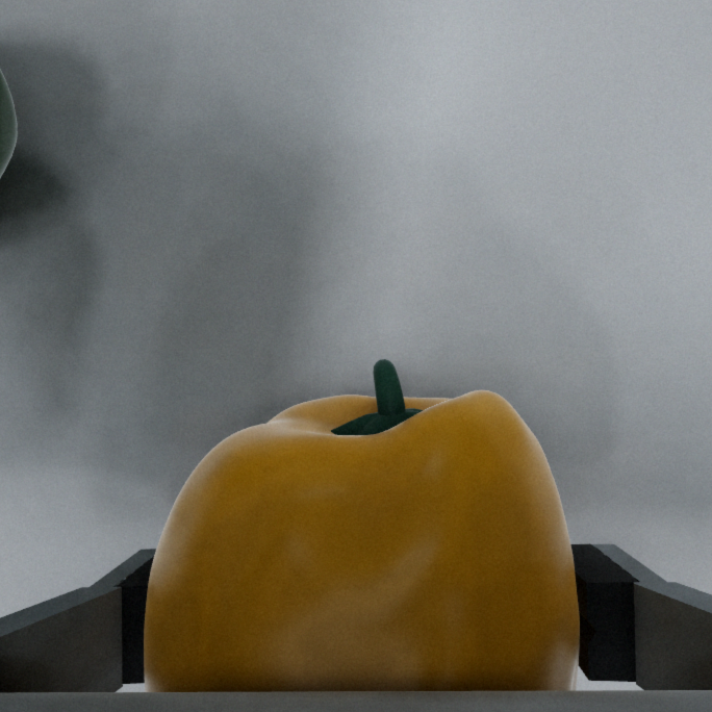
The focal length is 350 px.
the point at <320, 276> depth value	0.113 m
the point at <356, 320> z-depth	0.111 m
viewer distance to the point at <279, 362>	0.112 m
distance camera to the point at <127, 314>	0.116 m
